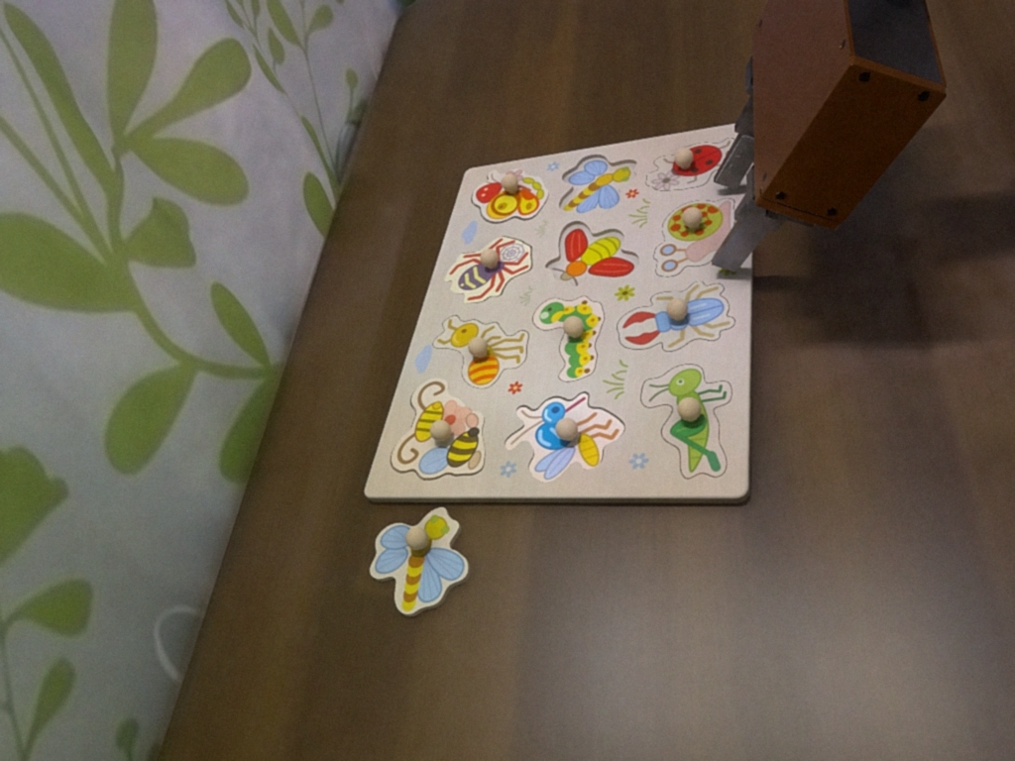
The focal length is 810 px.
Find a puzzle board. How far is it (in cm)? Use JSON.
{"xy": [595, 189], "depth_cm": 58.4}
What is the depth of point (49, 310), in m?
0.413
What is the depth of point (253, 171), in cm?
57.1
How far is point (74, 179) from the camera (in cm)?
42.8
